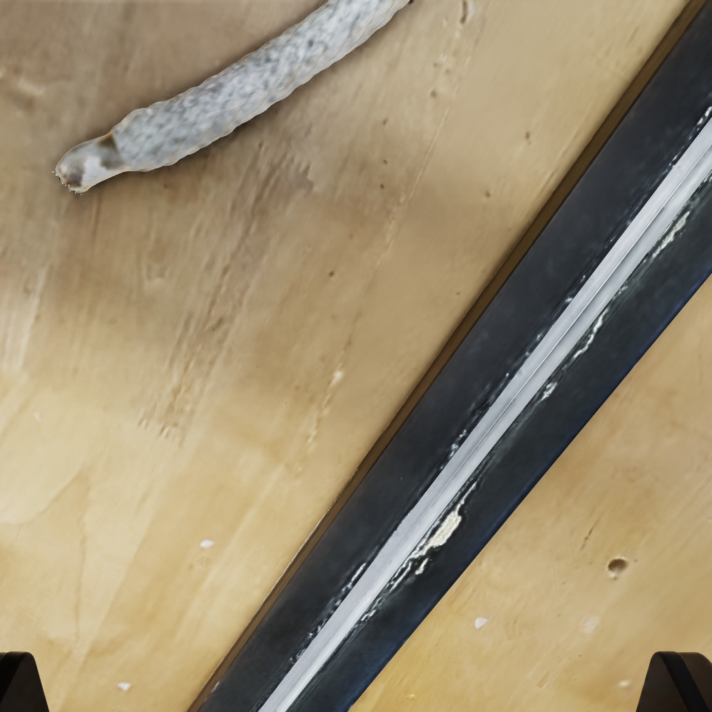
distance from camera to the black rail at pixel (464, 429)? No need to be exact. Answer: 30 centimeters.
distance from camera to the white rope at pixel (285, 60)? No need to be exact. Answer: 24 centimeters.
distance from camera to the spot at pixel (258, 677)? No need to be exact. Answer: 36 centimeters.
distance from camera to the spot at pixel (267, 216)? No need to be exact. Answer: 28 centimeters.
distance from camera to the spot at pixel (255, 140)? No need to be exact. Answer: 26 centimeters.
